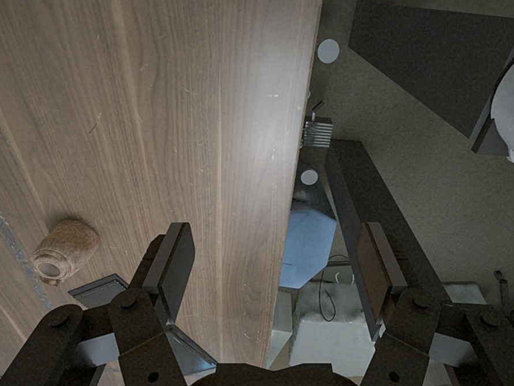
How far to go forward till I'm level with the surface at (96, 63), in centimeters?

28 centimeters or so.

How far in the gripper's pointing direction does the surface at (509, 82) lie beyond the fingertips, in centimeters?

The surface at (509, 82) is 26 centimeters ahead.

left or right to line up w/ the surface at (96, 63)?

From what I can see, left.

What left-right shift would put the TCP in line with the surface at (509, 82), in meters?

It's 0.27 meters right.

